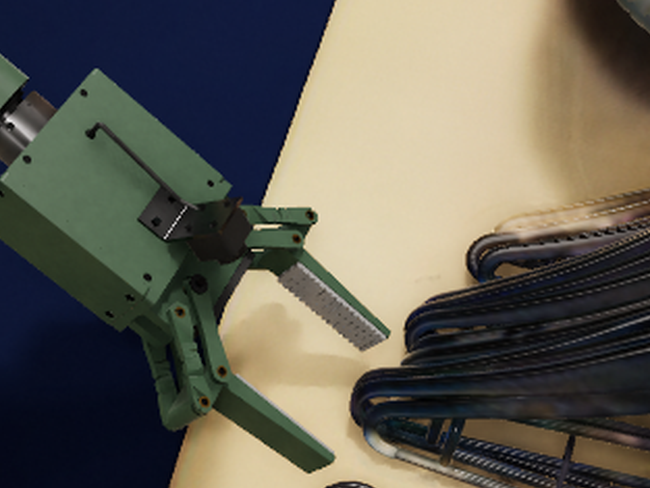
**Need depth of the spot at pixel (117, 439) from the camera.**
Depth: 0.615 metres.

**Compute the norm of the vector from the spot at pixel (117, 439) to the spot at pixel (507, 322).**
About 0.230 metres, straight-line.

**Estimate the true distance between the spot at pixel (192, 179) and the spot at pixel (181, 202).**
Around 0.022 metres.

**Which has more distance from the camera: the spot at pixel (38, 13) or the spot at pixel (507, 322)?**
The spot at pixel (38, 13) is the more distant one.

